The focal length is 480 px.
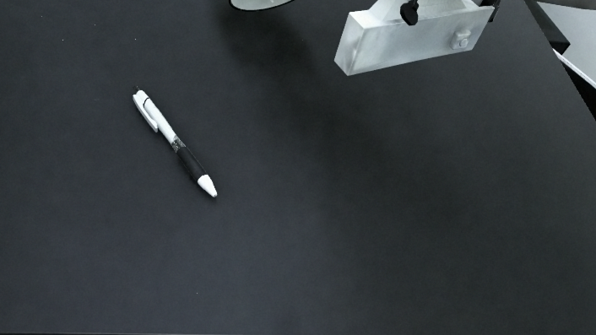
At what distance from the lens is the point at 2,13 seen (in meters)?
0.48

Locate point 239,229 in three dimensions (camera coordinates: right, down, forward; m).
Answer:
(-0.046, 0.051, 0.382)

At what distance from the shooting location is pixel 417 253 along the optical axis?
1.330ft

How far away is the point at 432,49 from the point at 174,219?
23.9 centimetres

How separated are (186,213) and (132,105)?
0.12m

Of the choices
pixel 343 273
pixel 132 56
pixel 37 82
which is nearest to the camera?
pixel 343 273

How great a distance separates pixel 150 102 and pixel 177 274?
0.17 metres

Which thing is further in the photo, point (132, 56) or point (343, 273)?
point (132, 56)

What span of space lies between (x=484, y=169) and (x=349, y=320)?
0.794 ft

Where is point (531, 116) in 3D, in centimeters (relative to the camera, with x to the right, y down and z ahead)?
(28.5, -6.1, 58.0)

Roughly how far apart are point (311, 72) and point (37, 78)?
26.2 centimetres

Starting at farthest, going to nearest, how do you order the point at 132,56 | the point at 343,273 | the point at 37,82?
the point at 132,56 → the point at 37,82 → the point at 343,273

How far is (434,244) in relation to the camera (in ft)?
1.36

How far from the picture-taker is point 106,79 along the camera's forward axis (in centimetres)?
45.7

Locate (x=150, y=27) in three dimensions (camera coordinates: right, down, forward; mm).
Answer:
(-152, -144, 521)

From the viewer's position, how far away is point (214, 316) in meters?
0.33

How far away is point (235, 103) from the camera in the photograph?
0.47 m

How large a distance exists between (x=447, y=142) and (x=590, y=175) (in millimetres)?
177

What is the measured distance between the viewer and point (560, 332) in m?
0.38

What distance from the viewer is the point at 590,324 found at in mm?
396

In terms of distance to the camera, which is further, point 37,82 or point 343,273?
point 37,82

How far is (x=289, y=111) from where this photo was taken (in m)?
0.48
